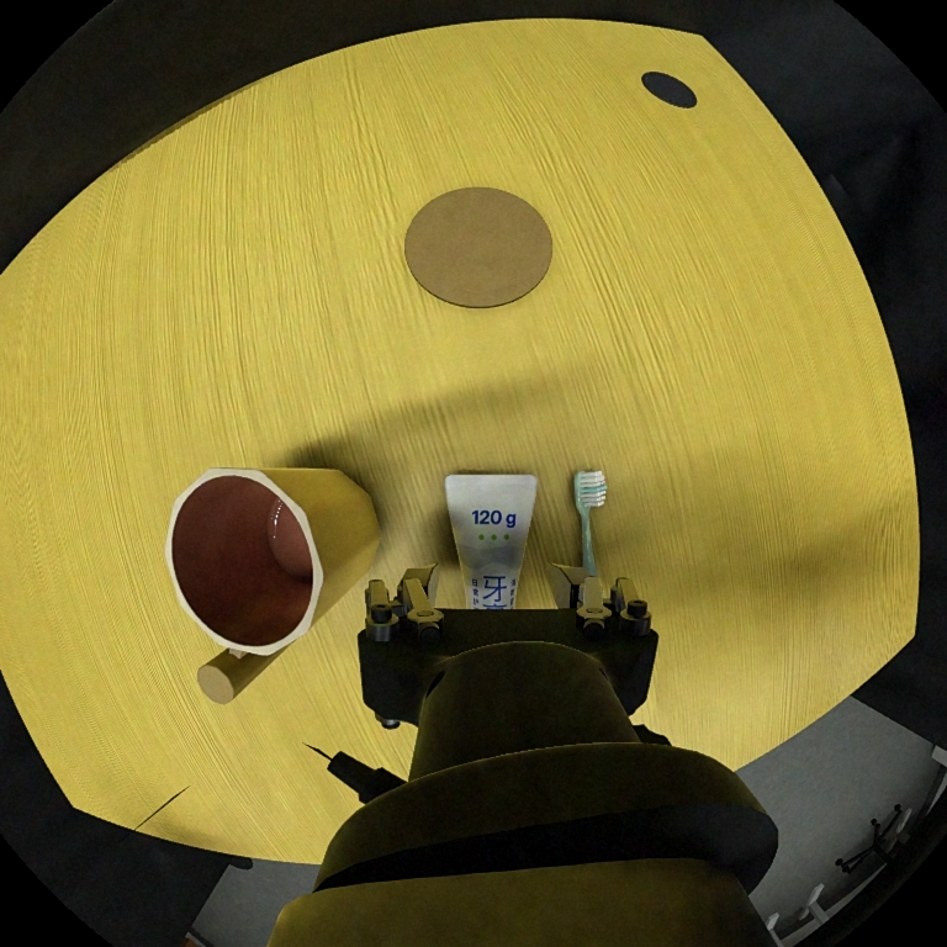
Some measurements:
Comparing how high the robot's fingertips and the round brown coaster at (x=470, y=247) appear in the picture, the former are lower.
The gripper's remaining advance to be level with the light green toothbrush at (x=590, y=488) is 0.7 centimetres.
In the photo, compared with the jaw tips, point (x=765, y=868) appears lower.
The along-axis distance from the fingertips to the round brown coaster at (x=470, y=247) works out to 2.9 centimetres.
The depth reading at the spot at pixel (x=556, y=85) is 24.8 centimetres.
